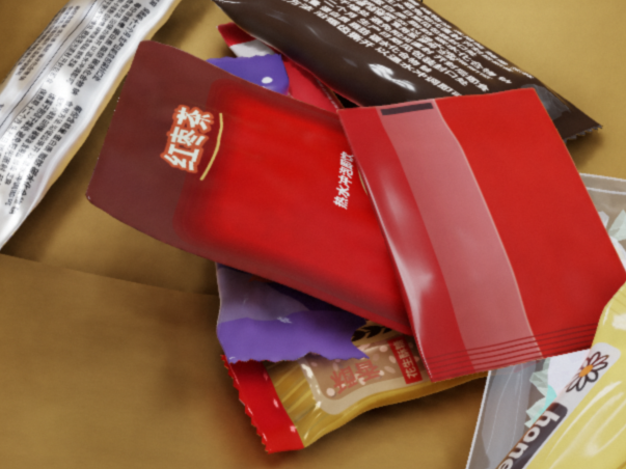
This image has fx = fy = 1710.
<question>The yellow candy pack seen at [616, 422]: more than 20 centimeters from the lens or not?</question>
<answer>Yes</answer>
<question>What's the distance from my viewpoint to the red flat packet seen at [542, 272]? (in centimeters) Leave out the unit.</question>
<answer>39.7</answer>
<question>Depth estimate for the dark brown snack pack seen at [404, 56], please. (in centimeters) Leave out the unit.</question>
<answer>45.3</answer>
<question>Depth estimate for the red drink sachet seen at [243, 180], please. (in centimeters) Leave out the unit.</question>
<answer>40.0</answer>
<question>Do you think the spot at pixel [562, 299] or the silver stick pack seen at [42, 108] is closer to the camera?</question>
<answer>spot at pixel [562, 299]</answer>
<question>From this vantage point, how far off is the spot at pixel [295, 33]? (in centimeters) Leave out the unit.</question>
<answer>46.6</answer>
